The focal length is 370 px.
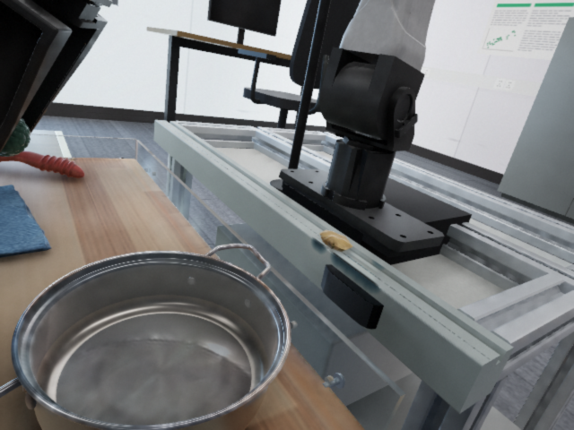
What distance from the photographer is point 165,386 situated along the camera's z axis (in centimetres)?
14.9

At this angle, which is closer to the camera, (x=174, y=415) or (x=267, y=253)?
(x=174, y=415)

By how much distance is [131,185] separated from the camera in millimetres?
343

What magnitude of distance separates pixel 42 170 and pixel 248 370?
10.73 inches

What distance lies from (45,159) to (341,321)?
390 millimetres

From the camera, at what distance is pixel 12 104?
0.162m

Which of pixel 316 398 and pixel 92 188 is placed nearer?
pixel 316 398

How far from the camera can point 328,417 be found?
152 millimetres

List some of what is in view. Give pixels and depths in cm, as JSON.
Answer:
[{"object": "green vegetable", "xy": [21, 139], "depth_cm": 18.2}, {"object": "spoon", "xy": [61, 166], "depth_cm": 32.3}, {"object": "silver metal pot", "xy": [213, 345], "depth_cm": 17.5}]

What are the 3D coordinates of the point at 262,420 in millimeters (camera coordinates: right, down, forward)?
(-10, 80, 145)

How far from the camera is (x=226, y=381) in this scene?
157mm

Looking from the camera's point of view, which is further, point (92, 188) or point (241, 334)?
point (92, 188)

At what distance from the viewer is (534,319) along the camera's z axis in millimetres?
274

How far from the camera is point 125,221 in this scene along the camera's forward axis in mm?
276

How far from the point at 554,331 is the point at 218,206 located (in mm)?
1477

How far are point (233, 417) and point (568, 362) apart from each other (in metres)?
0.602

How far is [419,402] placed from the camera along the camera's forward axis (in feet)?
0.953

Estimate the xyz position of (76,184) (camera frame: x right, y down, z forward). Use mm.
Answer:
(-183, -27, 324)
